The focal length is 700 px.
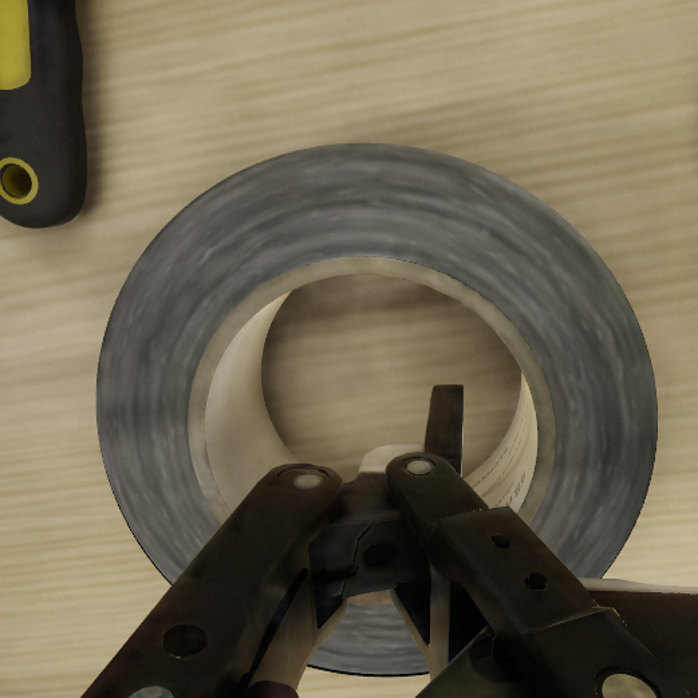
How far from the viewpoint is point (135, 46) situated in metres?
0.190

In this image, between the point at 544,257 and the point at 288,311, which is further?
the point at 288,311

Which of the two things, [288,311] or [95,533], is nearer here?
[288,311]

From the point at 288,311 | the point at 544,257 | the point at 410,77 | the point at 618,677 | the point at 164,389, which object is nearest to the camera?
the point at 618,677

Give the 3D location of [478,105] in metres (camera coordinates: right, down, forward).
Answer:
(0.033, -0.062, 0.179)

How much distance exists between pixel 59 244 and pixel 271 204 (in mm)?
89

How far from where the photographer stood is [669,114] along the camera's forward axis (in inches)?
6.77

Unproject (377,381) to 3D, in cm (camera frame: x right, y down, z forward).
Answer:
(0.8, 0.9, 20.2)

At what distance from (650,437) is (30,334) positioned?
0.573 feet

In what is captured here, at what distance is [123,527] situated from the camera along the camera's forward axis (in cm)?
22.7

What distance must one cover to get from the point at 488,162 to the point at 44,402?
0.487ft

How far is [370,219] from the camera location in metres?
0.143

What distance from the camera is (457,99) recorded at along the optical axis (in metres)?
0.180

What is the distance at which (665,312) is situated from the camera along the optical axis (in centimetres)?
18.4

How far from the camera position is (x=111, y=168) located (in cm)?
19.9

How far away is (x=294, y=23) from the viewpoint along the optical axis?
182 millimetres

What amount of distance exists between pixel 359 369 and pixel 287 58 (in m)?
0.083
